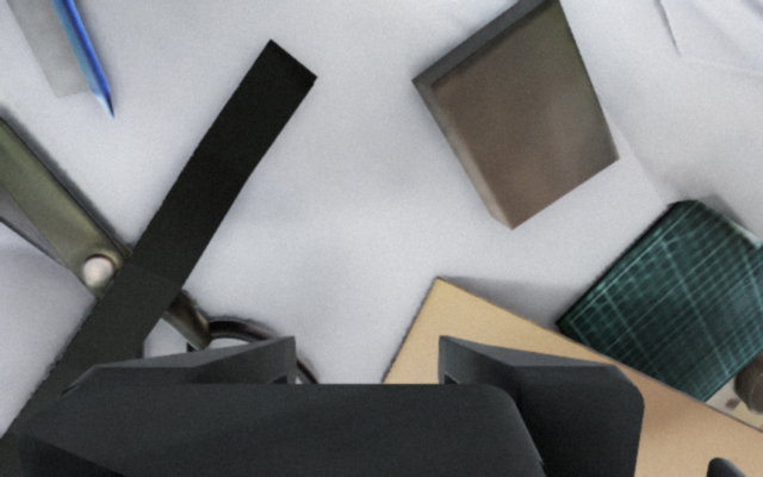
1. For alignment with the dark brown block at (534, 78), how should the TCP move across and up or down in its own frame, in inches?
right: 2.9 / up: 3.6
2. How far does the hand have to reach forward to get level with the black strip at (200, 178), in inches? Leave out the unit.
2.3
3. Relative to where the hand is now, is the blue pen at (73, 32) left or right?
left
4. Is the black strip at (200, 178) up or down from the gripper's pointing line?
up
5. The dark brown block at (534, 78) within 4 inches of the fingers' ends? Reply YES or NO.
NO
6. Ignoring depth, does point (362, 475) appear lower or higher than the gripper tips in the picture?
lower
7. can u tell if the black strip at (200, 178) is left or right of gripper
left
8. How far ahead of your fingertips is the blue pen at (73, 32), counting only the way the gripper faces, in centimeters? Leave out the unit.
3.7
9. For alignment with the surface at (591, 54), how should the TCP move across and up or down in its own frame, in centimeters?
right: 11.2 / up: 10.6
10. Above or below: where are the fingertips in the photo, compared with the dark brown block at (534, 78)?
below
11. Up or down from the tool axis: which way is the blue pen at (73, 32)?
up
